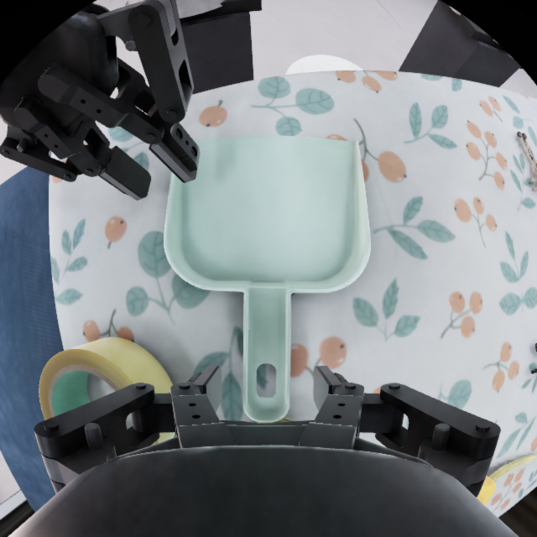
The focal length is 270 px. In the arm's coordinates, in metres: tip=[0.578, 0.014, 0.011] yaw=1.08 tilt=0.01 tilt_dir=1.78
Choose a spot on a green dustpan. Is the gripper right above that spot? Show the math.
Green dustpan: pixel (271, 222)
Where the gripper would land: (267, 366)
Error right in the image ≈ 0.004 m
Error up in the image ≈ 0.102 m
Image right, in the arm's axes = (cos(yaw), sin(yaw)) = (cos(1.08), sin(1.08)) = (0.471, 0.882)
Image up, in the arm's axes = (-sin(yaw), cos(yaw)) = (-0.882, 0.471)
Move = error right * image right + error up * image up = 0.004 * (0.471, 0.882) + 0.102 * (-0.882, 0.471) = (-0.088, 0.052) m
Target = tip + move = (0.578, 0.014) + (-0.088, 0.052) = (0.490, 0.066) m
Distance to move = sqrt((-0.088)^2 + 0.052^2) = 0.102 m
Lined up (within 0.02 m)? 0.102 >= 0.02, so no
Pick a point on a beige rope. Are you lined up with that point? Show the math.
Beige rope: pixel (523, 140)
Where the gripper would land: (267, 366)
Error right in the image ≈ 0.315 m
Error up in the image ≈ 0.226 m
Image right, in the arm's axes = (cos(yaw), sin(yaw)) = (cos(1.08), sin(1.08)) = (0.471, 0.882)
Image up, in the arm's axes = (-sin(yaw), cos(yaw)) = (-0.882, 0.471)
Move = error right * image right + error up * image up = 0.315 * (0.471, 0.882) + 0.226 * (-0.882, 0.471) = (-0.051, 0.384) m
Target = tip + move = (0.578, 0.014) + (-0.051, 0.384) = (0.527, 0.398) m
Distance to move = sqrt((-0.051)^2 + 0.384^2) = 0.387 m
Lined up (within 0.02 m)? 0.387 >= 0.02, so no
